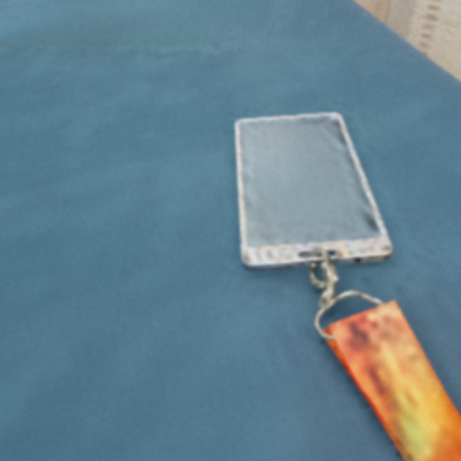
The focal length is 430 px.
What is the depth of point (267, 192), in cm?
18.0
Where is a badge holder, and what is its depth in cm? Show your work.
Location: (307, 182)
Edge pixels: (239, 233), (382, 222)
Span in the image = sqrt((382 - 239)^2 + (233 - 222)^2) = 143 px
Actual span: about 5.5 cm
Depth = focal length * actual span / span in the image = 430 * 5.5 / 143 = 16.5 cm
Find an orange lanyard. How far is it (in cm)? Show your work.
Location: (382, 363)
Edge pixels: (384, 429), (444, 389)
Span in the image = sqrt((444 - 384)^2 + (429 - 389)^2) = 72 px
Actual span: about 1.9 cm
Depth = focal length * actual span / span in the image = 430 * 1.9 / 72 = 11.3 cm
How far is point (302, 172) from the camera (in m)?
0.189
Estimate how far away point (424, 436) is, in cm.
10.7
